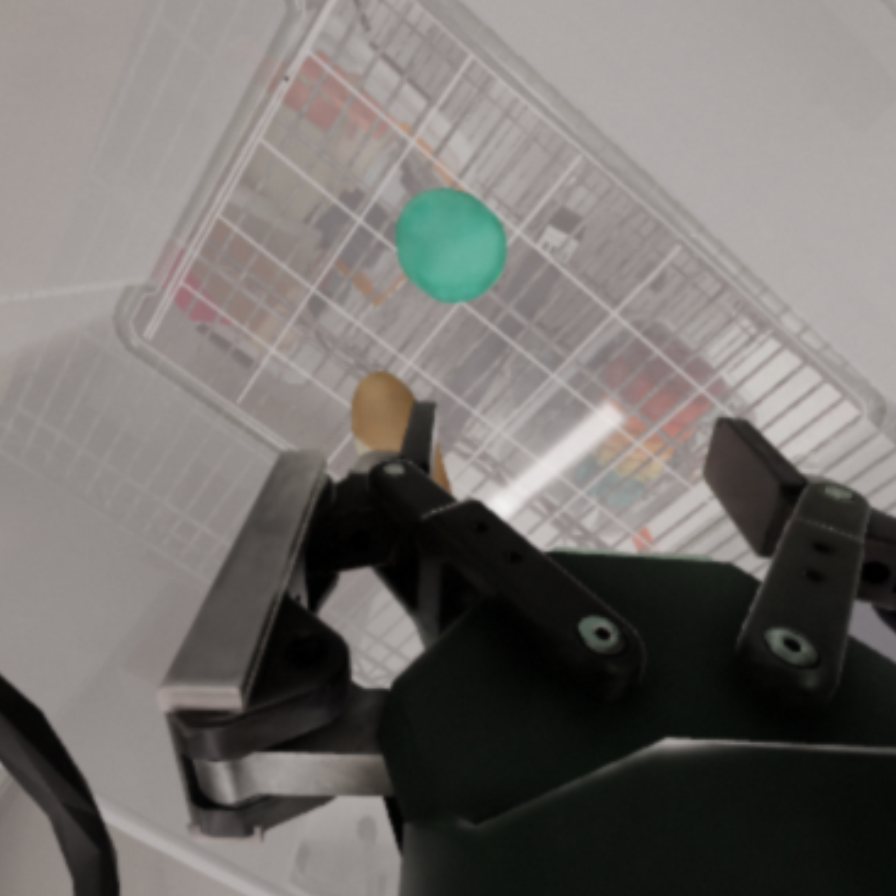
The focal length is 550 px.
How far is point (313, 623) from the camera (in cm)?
8.0
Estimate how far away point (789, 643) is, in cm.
7.5
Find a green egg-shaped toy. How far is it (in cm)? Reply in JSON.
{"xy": [448, 240], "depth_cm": 30.1}
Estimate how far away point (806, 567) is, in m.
0.089
